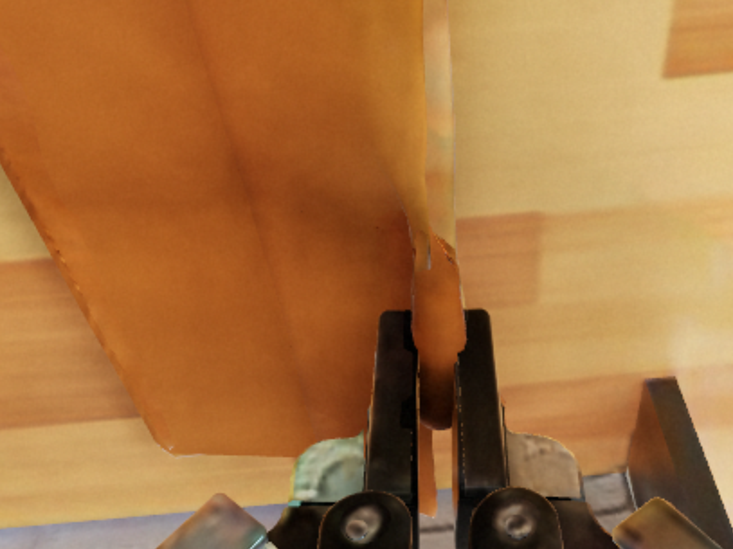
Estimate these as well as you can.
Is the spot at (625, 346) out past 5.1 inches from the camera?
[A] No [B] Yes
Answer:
B
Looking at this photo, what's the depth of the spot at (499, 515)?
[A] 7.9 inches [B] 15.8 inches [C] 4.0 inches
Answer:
C
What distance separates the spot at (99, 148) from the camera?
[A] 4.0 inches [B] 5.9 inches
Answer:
B
